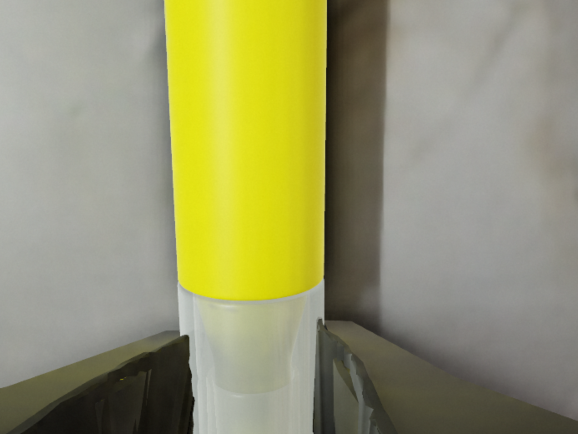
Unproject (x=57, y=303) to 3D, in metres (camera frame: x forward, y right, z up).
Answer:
(0.077, -0.027, -0.010)

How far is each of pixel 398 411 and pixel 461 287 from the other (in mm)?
46

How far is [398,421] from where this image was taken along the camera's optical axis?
0.031m

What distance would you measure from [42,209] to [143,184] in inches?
0.47

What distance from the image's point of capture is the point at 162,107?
0.071 m

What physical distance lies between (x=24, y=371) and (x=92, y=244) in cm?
1.8

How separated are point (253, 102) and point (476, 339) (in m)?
0.041

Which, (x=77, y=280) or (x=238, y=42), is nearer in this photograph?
(x=238, y=42)

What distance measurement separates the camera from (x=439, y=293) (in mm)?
76

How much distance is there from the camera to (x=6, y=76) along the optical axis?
0.071m

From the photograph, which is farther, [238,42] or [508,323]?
[508,323]

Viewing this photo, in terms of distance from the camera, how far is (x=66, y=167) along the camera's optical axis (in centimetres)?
7.3

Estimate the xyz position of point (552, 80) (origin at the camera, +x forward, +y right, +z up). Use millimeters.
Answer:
(70, 29, 15)

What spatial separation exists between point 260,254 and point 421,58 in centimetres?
2.9

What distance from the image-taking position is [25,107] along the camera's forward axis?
0.234ft

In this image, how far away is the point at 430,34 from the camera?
69 millimetres

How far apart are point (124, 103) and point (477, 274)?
0.044 meters

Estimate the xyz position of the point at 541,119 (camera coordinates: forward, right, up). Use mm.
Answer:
(71, 28, 11)

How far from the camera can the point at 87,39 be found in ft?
0.229

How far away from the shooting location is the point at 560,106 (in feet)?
0.233
